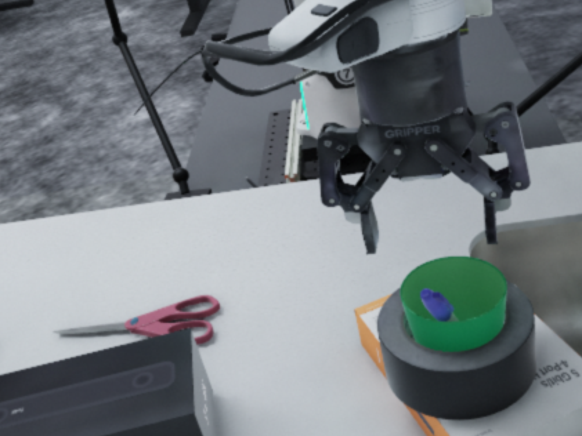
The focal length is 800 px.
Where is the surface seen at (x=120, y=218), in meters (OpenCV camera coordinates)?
(-0.216, 0.001, 1.022)

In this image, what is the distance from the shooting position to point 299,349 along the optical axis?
2.451ft

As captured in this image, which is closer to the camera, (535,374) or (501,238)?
(535,374)

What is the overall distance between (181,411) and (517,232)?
1.422ft

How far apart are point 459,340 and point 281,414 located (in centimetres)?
19.2

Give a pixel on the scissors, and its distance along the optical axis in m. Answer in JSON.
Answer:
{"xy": [156, 324], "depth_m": 0.808}

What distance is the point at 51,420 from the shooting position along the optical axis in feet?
2.044

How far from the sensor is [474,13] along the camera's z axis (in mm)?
582

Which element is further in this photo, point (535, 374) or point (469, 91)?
point (469, 91)

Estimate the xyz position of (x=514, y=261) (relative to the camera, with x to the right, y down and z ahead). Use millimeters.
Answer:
(246, 48, 878)

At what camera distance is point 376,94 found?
0.533 meters

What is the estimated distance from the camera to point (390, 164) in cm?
57.2

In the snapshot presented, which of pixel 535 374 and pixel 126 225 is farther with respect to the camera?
pixel 126 225

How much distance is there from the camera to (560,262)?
2.870 ft

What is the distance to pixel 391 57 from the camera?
51.4 cm

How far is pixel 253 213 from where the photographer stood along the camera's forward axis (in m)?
0.968

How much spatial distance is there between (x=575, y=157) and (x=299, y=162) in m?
0.444

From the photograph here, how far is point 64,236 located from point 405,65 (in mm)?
627
